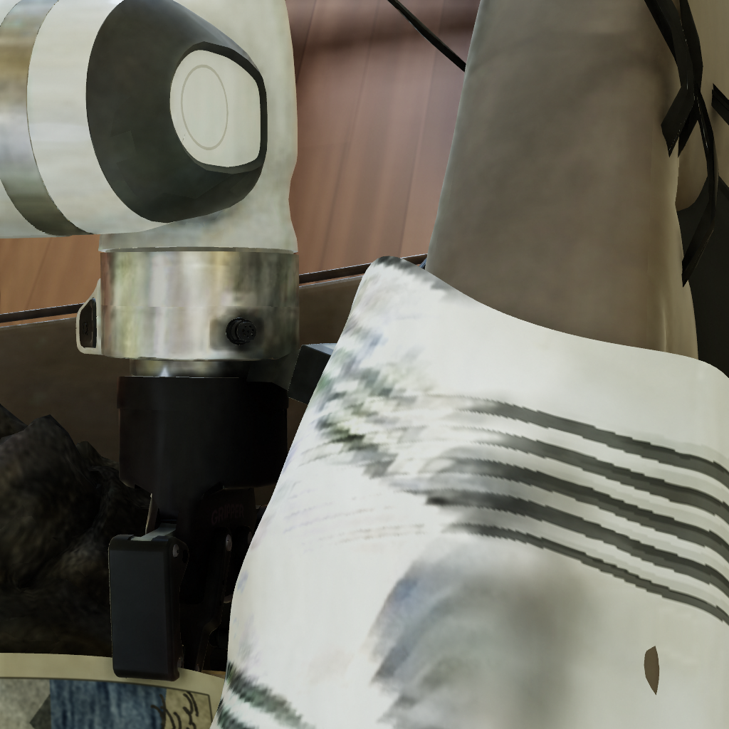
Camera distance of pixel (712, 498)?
Roughly 56 centimetres

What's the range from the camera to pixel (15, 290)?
Roughly 187 centimetres

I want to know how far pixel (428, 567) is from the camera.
Roughly 51 centimetres

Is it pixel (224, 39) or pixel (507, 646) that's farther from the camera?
Pixel (224, 39)

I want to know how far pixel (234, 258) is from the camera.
Roughly 72 centimetres

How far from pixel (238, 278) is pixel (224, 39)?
Roughly 10 centimetres

